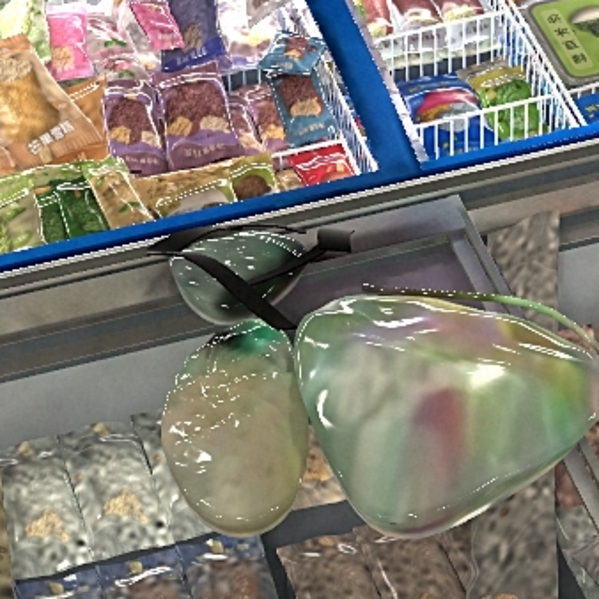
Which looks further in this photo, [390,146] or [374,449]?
[390,146]

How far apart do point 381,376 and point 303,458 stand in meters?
0.111

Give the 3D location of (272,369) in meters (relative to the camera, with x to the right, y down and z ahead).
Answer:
(-0.027, 0.069, 2.280)

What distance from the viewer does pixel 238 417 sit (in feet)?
7.320

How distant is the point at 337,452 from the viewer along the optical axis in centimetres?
218.0

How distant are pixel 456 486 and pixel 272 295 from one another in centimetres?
35.6

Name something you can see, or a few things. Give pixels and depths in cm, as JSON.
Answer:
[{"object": "shiny bag", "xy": [438, 422], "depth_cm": 218.9}]

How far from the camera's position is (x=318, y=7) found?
9.132 ft

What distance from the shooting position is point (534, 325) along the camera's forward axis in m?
2.341

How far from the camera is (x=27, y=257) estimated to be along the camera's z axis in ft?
8.283

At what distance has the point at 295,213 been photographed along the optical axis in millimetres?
2527

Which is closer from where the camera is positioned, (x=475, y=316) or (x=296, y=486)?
(x=296, y=486)

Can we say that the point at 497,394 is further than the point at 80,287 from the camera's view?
No

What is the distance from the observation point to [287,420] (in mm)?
2233

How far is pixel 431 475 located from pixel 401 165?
54.8 centimetres

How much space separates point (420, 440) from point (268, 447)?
0.149m

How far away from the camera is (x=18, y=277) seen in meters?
2.474

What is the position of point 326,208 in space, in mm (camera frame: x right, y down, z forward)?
(30, -100, 2531)
